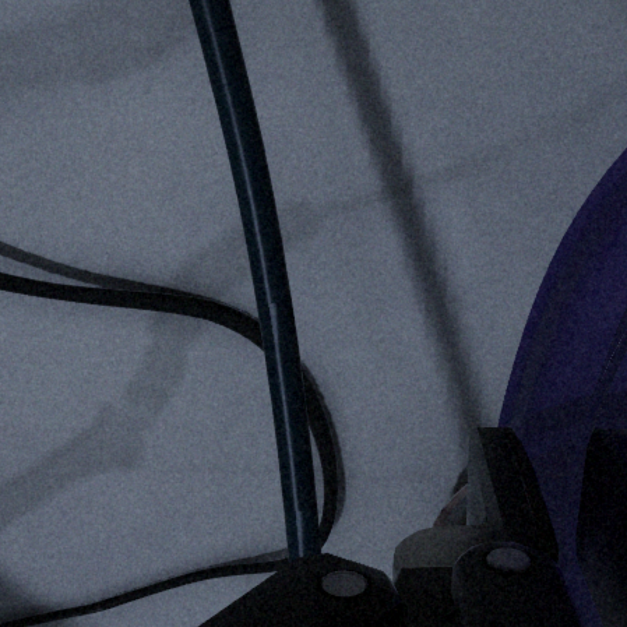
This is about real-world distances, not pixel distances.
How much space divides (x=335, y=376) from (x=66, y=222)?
110 mm

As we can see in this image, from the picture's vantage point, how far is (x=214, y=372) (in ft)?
1.352

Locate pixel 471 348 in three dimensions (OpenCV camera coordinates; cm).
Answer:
(5.6, 1.2, 40.0)

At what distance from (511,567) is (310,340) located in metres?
0.282

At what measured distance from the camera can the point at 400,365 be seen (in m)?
0.407

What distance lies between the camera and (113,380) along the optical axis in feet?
1.366

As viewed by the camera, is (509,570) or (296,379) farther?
(296,379)

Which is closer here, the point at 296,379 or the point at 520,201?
the point at 296,379

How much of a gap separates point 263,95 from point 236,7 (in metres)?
0.028

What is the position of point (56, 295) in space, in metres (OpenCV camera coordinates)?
(-0.082, -0.006, 0.369)

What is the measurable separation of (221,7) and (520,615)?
172 millimetres

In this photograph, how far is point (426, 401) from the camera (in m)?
0.419

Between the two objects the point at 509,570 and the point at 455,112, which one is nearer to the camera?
the point at 509,570

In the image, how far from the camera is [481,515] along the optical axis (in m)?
0.151

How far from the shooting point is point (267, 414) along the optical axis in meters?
0.427

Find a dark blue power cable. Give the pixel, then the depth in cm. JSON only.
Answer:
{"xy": [221, 37], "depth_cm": 25.1}

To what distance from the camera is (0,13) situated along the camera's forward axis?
1.044 feet

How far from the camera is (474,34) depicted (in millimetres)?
318
